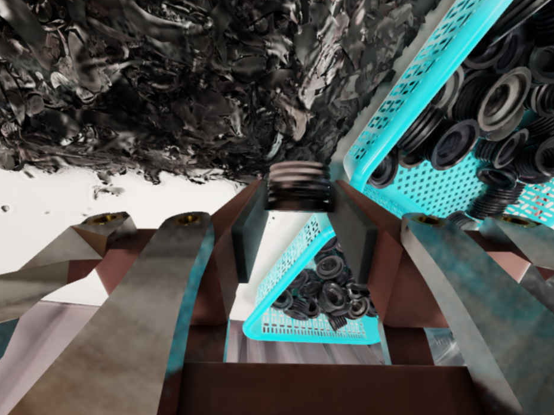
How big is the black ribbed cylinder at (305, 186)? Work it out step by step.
True size ≈ 3.1 cm
Edges: (269, 186), (328, 186)
Apparent size = 328 - 269 = 59 px
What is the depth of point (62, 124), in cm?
10.6
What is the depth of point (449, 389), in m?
0.018
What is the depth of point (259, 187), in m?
0.094
